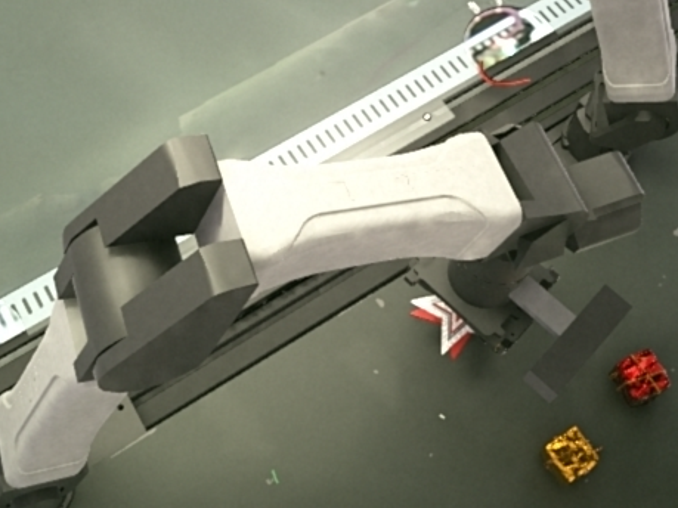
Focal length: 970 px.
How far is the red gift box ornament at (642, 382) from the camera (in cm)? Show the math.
Physical size: about 4.3 cm
Edge pixels: (625, 357), (654, 400)
Size in the image = sqrt((654 - 625)^2 + (400 - 357)^2) = 52 px
Depth = focal length * physical size / size in the image = 970 * 4.3 / 52 = 80.2 cm
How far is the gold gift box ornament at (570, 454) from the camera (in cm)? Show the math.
Physical size: about 3.9 cm
Edge pixels: (550, 471), (587, 441)
Size in the image = sqrt((587 - 550)^2 + (471 - 441)^2) = 48 px
Depth = focal length * physical size / size in the image = 970 * 3.9 / 48 = 78.8 cm
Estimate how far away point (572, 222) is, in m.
0.606
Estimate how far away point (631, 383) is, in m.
0.816
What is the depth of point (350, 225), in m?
0.520
